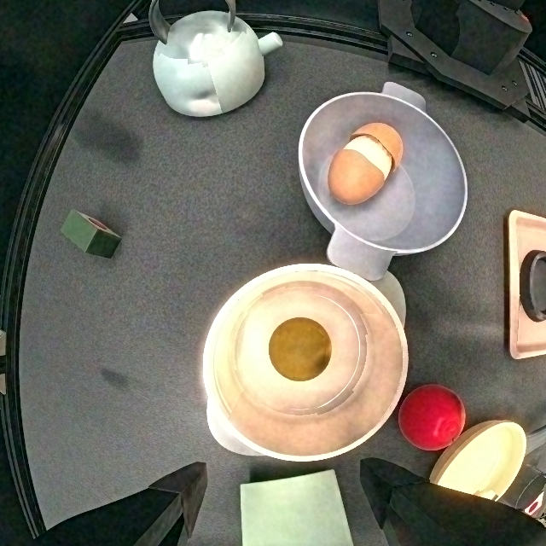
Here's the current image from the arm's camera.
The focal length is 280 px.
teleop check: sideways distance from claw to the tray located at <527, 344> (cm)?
right by 24.9
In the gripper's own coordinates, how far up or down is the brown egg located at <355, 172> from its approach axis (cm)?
up by 13.2
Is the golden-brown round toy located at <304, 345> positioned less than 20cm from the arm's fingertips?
yes
